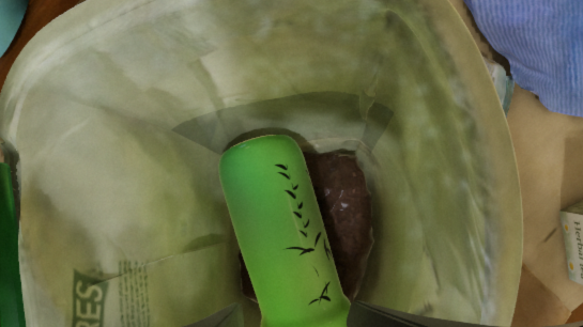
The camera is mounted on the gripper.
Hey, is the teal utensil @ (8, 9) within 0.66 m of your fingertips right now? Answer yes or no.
yes

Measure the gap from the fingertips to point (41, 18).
roughly 0.318 m

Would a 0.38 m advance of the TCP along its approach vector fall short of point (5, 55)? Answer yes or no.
no

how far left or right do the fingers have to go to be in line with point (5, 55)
0.261 m left

